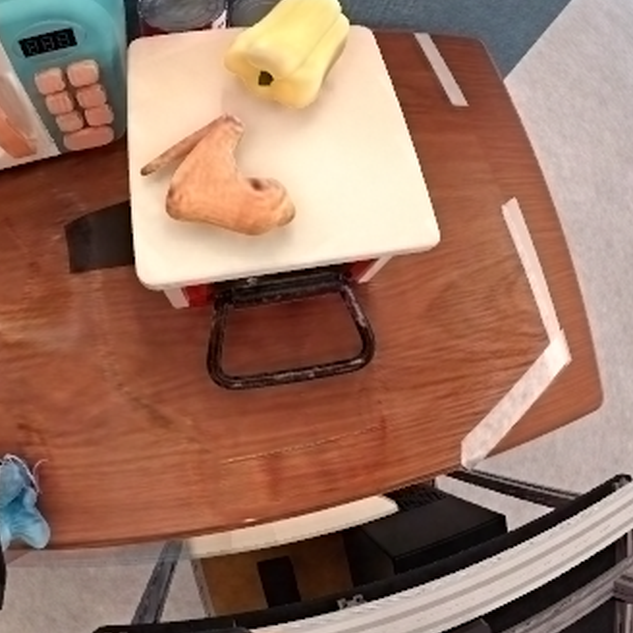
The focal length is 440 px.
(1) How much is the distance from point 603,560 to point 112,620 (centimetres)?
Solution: Approximately 96.9 cm.
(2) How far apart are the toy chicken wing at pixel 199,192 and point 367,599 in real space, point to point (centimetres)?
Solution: My estimate is 31.2 cm.
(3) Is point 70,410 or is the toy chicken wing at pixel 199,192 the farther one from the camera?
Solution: Point 70,410 is further.
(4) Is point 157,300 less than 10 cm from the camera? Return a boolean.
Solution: false
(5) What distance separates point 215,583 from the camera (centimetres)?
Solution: Around 69.3 cm.
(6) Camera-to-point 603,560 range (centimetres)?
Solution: It's roughly 34.0 cm from the lens.
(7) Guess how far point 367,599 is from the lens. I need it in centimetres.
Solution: It's about 29.7 cm away.
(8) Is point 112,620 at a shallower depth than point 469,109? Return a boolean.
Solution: false
